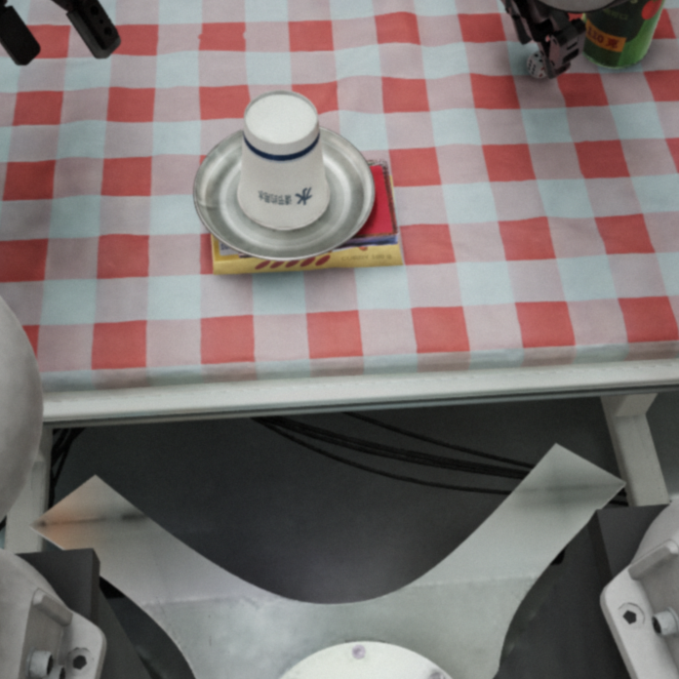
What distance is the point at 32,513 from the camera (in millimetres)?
1412

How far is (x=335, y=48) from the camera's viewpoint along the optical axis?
928 mm

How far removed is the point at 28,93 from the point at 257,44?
20.8 cm

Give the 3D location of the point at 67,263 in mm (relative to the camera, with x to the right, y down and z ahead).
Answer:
(-213, -59, 794)

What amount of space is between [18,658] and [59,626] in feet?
0.231

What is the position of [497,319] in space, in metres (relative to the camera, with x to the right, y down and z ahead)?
(0.121, -0.015, 0.779)

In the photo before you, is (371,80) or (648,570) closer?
(648,570)

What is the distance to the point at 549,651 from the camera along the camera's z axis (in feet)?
2.889

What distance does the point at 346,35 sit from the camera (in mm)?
934

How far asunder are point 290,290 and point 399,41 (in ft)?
0.945

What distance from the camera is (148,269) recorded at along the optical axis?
2.607ft

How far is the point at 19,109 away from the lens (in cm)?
87.7

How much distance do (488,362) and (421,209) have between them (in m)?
0.148

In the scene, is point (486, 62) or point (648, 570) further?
point (486, 62)

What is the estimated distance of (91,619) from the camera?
633 millimetres

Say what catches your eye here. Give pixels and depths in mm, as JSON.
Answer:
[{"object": "white paper cup", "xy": [291, 186], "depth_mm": 739}, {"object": "silver plate", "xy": [357, 192], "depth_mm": 791}]

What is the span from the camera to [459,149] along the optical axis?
2.835 feet

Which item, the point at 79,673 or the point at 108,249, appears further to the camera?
the point at 108,249
